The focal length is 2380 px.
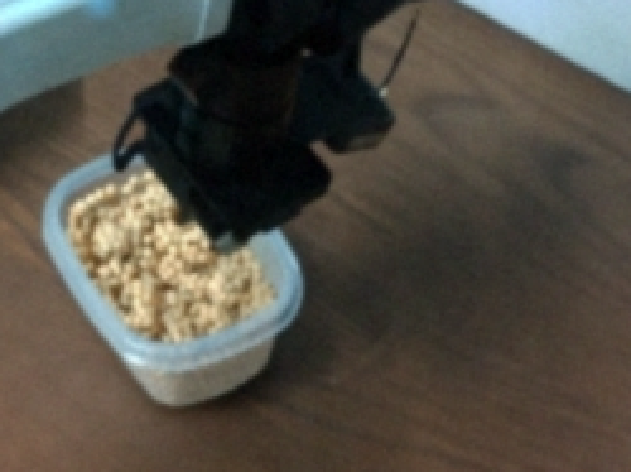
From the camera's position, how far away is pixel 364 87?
1330 millimetres

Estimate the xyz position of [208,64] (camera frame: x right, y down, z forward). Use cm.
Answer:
(-5.3, -8.5, 118.3)

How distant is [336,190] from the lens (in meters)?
1.507

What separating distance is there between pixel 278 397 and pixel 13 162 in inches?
10.05

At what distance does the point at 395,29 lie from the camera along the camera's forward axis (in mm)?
1604

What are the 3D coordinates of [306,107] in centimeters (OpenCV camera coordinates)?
(-0.5, -7.0, 129.8)

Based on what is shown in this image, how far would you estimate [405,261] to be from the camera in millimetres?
1468

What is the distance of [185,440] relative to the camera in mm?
1378

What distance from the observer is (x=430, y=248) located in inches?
58.05

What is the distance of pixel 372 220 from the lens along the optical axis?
4.887 ft

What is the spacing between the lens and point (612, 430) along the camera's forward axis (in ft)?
4.537

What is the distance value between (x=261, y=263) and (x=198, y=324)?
2.12 inches
